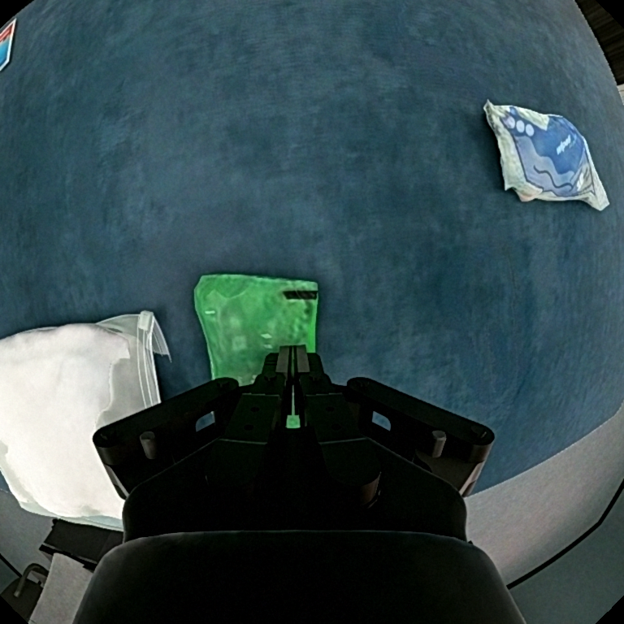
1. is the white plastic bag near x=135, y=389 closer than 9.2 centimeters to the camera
No
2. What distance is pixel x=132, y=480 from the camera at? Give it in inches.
2.4 inches
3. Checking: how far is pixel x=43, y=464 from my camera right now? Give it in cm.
13.7 centimeters
